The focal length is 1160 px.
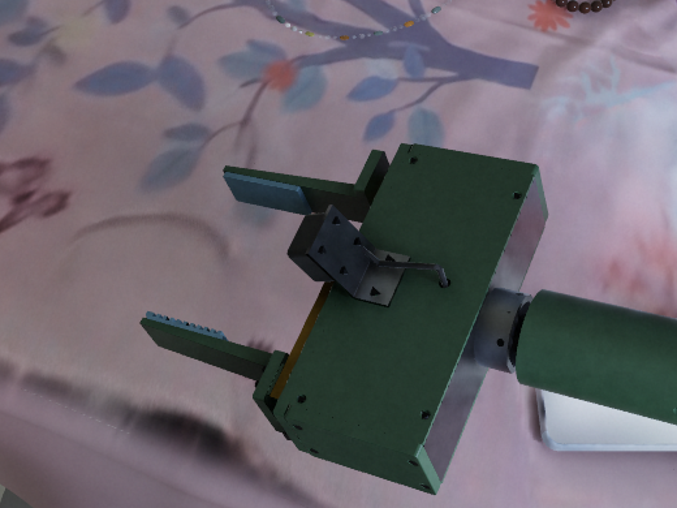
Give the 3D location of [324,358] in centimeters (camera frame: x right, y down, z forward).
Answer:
(-0.6, 4.7, 51.8)

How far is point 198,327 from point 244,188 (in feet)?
0.293

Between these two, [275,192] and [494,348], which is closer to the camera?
[494,348]

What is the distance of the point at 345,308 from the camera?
530 millimetres

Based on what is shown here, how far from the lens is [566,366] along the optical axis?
49.4 cm

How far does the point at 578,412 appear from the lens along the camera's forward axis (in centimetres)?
71.3

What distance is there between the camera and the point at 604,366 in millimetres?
486

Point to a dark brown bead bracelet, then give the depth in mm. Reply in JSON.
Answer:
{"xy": [585, 5], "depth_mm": 868}

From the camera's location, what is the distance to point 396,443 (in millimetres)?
486

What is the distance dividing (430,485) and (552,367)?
7.3cm

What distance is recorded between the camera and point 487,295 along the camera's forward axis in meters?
0.519

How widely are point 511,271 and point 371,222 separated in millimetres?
69

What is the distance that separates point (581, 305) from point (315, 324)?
11.8 centimetres

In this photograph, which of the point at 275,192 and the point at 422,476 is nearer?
the point at 422,476

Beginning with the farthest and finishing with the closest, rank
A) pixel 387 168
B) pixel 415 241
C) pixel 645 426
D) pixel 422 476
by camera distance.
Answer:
pixel 645 426 → pixel 387 168 → pixel 415 241 → pixel 422 476

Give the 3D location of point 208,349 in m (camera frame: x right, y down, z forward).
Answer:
(-0.062, 0.046, 0.554)

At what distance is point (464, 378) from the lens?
514 millimetres

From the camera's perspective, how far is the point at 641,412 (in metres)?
0.490
